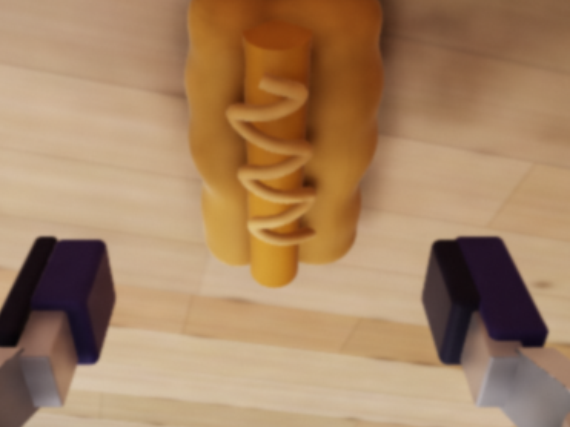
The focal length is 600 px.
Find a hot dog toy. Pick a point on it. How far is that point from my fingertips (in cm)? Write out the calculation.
Where the fingertips would meet: pixel (268, 268), depth ≈ 15.1 cm
Hot dog toy: pixel (249, 146), depth ≈ 15.6 cm
Ahead = object depth − fingertip depth = 15.6 − 15.1 = 0.5 cm
Right of the fingertips ≈ -0.5 cm
Down from the fingertips ≈ -3.0 cm
Total distance = √(ahead² + right² + down²) = √(0.5² + (-0.5)² + (-3.0)²) = 3.1 cm
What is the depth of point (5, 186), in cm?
20.1
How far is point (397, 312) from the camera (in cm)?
25.3
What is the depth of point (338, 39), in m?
0.138
